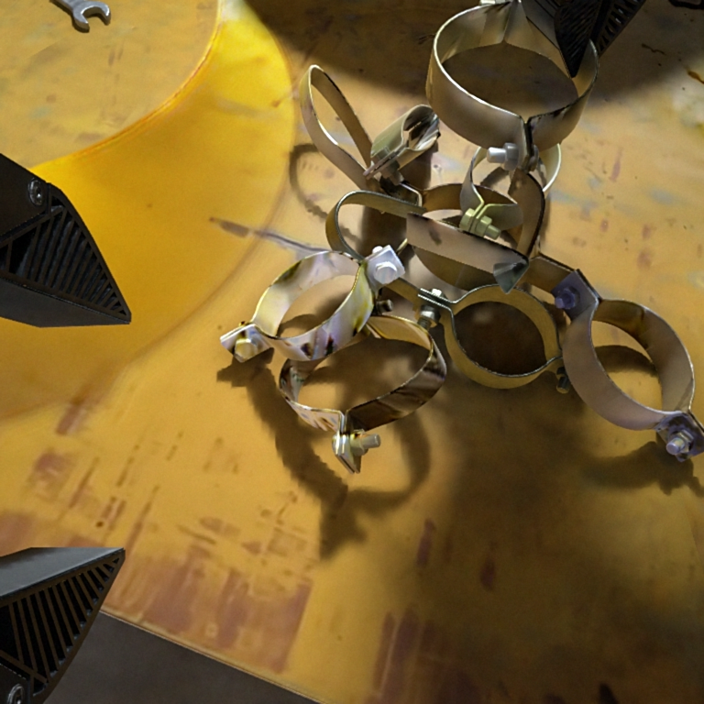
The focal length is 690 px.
[INFO] gripper-frame up/down to the metal pipe clamp @ (571, 301): Up 6.4cm.
[INFO] offset from gripper axis to the spot at pixel (367, 149): Right 5.9cm, up 16.7cm.
[INFO] side shift to align with the metal pipe clamp @ (571, 301): Right 16.4cm.
[INFO] hand move to the spot at pixel (613, 677): Right 16.9cm, down 10.3cm, forward 13.0cm.
[INFO] the spot at pixel (106, 481) offset above or below gripper aim (wrist camera): Down 2.3cm.
